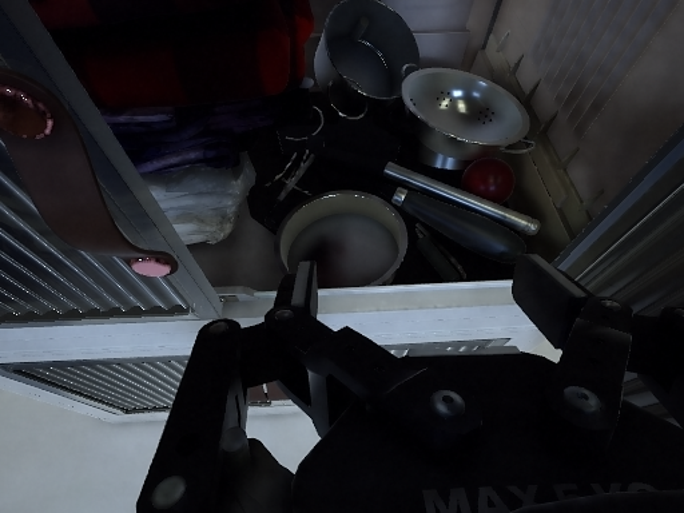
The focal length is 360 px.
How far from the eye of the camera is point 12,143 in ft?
0.32

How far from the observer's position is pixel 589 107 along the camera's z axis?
0.744 ft

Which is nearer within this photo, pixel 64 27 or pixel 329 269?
pixel 64 27

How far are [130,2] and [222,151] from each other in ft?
0.26

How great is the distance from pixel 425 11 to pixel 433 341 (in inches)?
11.65

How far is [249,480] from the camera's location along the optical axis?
0.232 ft

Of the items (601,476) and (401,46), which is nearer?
(601,476)

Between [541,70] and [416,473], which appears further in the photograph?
[541,70]

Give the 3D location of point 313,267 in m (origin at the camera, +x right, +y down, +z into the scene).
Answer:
(-0.011, 0.004, 0.143)

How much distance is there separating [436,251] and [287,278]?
0.15m

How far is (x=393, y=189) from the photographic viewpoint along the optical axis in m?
0.27

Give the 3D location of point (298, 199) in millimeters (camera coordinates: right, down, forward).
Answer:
(-37, -48, 307)

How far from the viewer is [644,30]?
187mm

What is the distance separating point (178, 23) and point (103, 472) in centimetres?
49.9

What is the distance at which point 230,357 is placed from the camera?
0.309 feet

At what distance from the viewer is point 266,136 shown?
34.8 cm

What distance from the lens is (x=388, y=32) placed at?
1.042 feet
